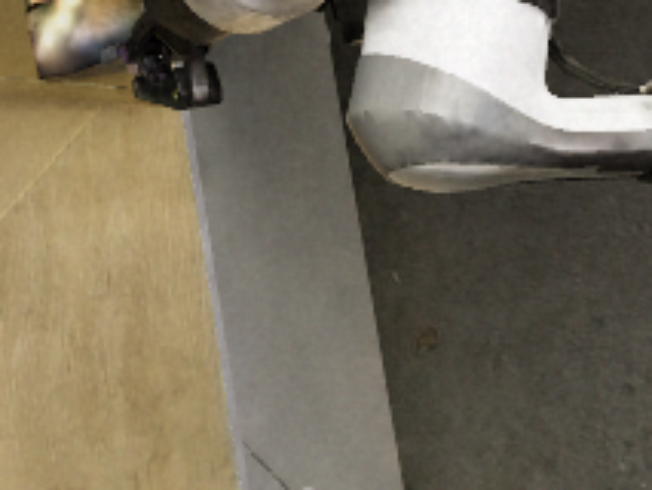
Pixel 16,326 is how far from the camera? 3.31 m
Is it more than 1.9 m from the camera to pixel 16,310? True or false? true
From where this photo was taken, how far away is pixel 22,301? 3.31 m
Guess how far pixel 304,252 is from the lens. 3.81 m
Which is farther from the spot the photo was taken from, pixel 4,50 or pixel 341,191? pixel 341,191
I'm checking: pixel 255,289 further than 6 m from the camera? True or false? false
